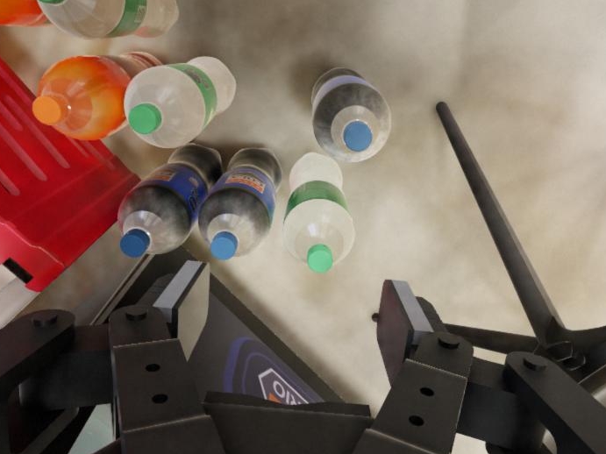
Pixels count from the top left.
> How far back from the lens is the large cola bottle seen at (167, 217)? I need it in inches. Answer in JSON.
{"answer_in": 22.6}
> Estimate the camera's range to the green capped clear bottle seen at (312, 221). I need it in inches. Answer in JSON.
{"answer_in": 22.3}
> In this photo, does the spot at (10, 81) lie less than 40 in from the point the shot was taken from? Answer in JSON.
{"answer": true}
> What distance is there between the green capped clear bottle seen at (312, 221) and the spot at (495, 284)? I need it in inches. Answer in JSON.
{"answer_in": 21.2}
